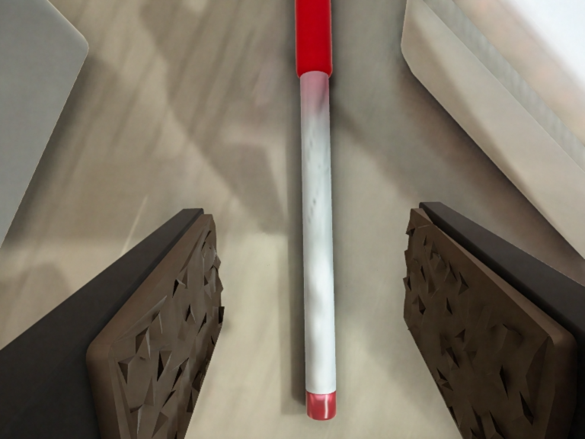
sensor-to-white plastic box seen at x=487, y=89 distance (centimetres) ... 9.9
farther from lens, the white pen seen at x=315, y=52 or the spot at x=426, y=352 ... white pen seen at x=315, y=52
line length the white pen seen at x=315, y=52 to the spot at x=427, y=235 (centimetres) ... 8.0
